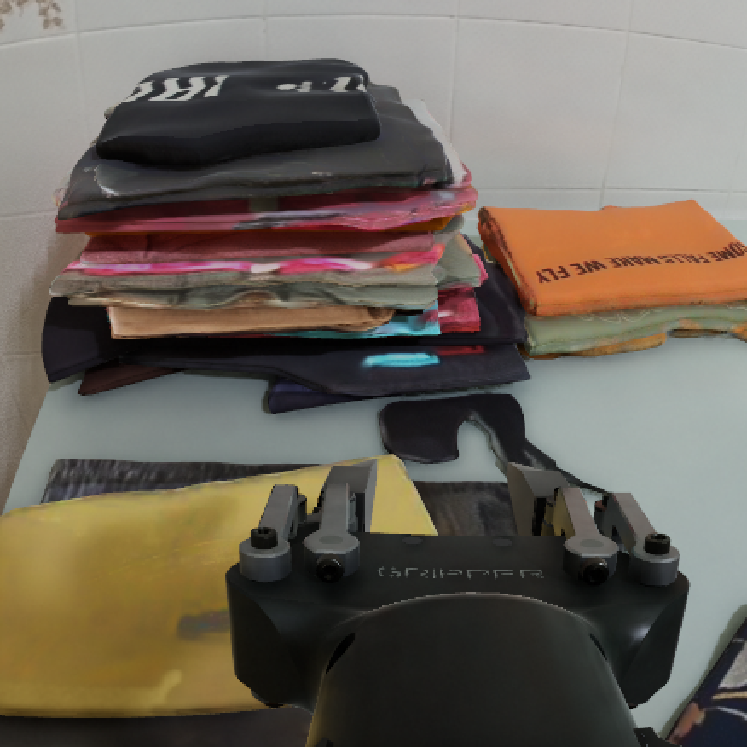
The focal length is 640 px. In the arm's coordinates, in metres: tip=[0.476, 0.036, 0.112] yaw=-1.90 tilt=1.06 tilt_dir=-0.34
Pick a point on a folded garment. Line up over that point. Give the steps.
Folded garment: pixel (335, 266)
Going straight down, the gripper lands at: (426, 614)
Offset right in the image ~ -0.067 m
Offset up in the image ~ 0.206 m
Image right, in the arm's axes = (cos(yaw), sin(yaw)) = (cos(-1.90), sin(-1.90)) = (-0.323, -0.946)
Image up, in the arm's axes = (-sin(yaw), cos(yaw)) = (0.946, -0.323)
Move = offset right * image right + offset up * image up = -0.067 * (-0.323, -0.946) + 0.206 * (0.946, -0.323) = (0.217, -0.003) m
New position = tip + move = (0.476, 0.036) + (0.217, -0.003) = (0.693, 0.033) m
Length of the move = sqrt(0.217**2 + (-0.003)**2) = 0.217 m
Lined up before the move (within 0.02 m)? 0.217 >= 0.02, so no
